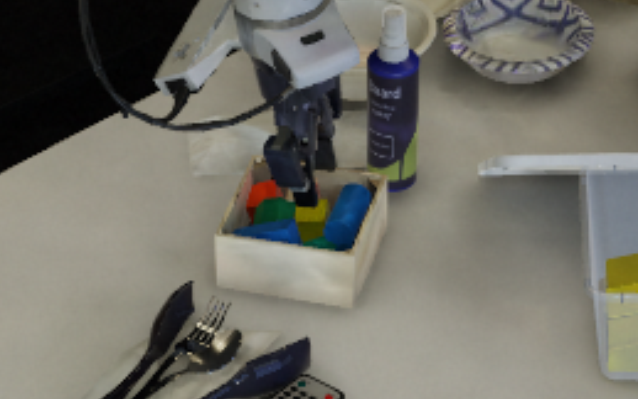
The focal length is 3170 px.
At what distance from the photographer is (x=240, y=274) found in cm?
289.5

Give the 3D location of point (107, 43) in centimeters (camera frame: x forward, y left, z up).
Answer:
(443.8, 29.7, 21.9)

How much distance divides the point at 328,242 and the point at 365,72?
0.820 ft

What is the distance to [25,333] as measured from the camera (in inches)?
112.53

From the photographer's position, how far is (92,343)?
284.7 centimetres

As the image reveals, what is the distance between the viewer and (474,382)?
280.1cm

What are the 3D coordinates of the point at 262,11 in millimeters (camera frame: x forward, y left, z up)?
(2746, 49, 163)

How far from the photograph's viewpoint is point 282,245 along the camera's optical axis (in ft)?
9.39

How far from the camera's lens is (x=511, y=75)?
3150 mm

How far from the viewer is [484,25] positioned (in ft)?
10.62

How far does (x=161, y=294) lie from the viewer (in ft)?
9.53

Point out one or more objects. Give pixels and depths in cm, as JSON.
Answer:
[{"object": "patterned paper bowl", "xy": [540, 23], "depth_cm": 324.0}, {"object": "spray bottle", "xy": [402, 102], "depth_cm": 296.5}, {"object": "long handled utensil", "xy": [267, 370], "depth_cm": 275.9}, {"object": "spoon", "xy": [200, 363], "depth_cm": 281.9}, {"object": "blue cylinder", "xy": [336, 227], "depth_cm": 290.0}]
